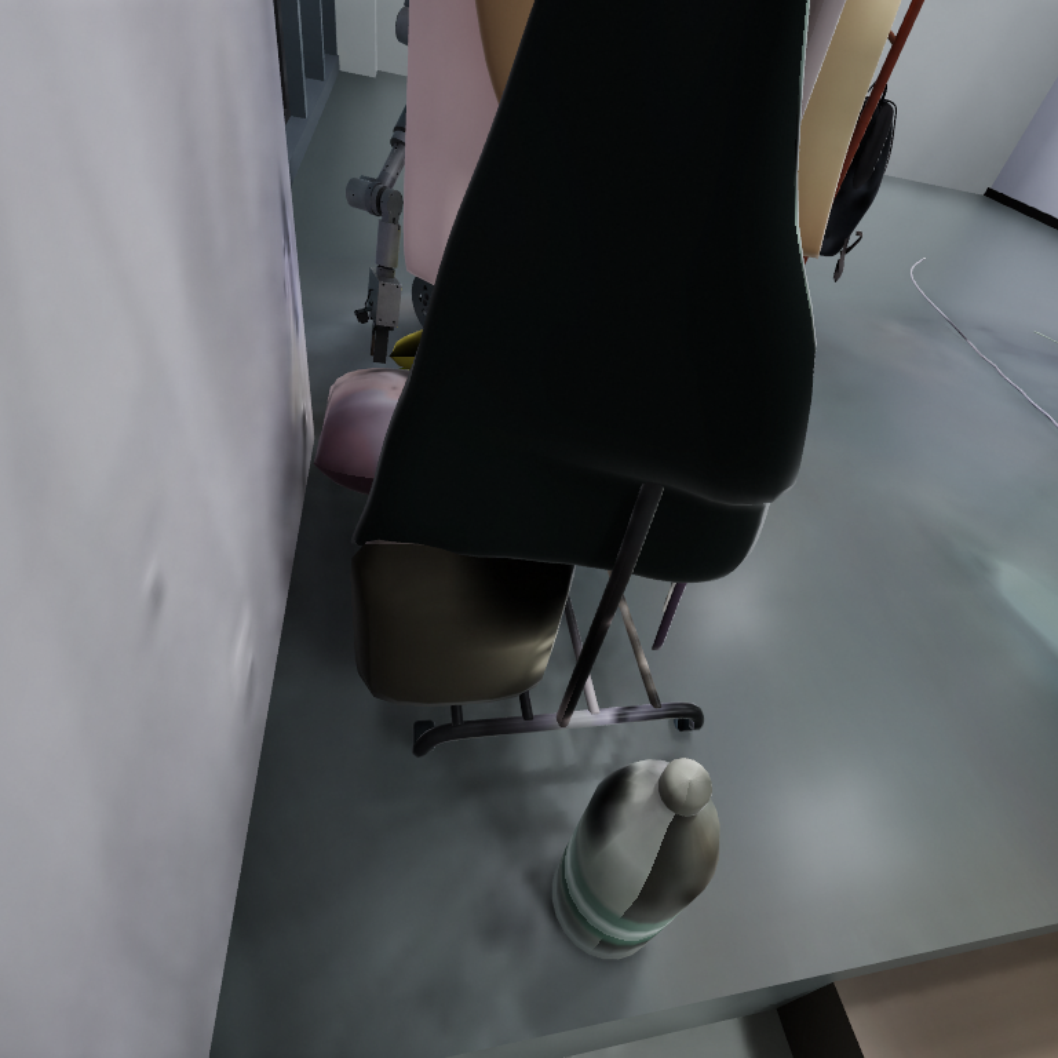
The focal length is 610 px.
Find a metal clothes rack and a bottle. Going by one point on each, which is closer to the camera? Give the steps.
Metal clothes rack: pixel (609, 601), depth ≈ 68.2 cm
Bottle: pixel (652, 863), depth ≈ 60.2 cm
Depths: 60.2 < 68.2
Answer: bottle
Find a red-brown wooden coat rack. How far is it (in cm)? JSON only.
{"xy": [900, 36], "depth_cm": 173.1}
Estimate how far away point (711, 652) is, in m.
1.172
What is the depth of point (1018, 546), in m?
1.659
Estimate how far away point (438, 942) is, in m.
0.749
